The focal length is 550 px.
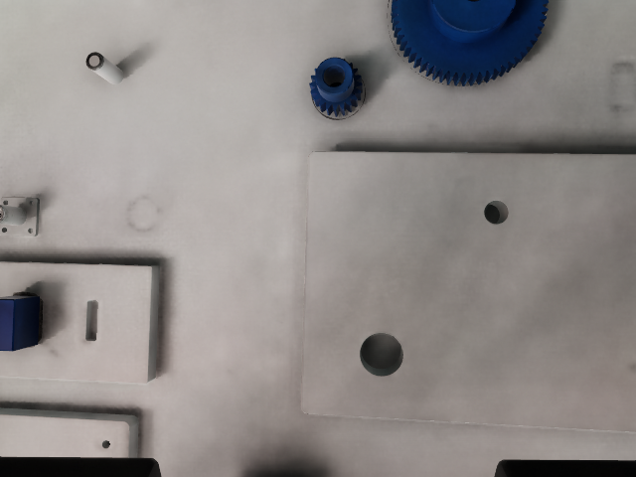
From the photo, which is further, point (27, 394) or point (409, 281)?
point (27, 394)

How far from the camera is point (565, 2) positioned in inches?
8.96

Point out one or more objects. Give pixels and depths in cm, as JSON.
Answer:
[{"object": "blue gear", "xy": [340, 99], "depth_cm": 22.1}]

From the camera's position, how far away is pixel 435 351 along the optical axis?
0.700ft

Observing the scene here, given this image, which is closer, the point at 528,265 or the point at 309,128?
the point at 528,265

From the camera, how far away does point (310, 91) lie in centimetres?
22.5

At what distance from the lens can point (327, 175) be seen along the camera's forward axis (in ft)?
0.722

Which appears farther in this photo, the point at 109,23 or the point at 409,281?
the point at 109,23

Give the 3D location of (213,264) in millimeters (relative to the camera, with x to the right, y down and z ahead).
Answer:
(-45, 11, 237)

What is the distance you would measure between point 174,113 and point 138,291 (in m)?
0.079

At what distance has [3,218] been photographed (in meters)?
0.228

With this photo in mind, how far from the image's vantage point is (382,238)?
217 mm

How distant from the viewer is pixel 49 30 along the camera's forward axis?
0.813 ft

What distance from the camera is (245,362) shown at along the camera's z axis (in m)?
0.234

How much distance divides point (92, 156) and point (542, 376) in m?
0.210

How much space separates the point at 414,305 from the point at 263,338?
6.6 cm

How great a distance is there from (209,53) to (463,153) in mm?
119

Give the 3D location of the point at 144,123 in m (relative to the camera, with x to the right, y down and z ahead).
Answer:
(-0.077, -0.051, 0.242)
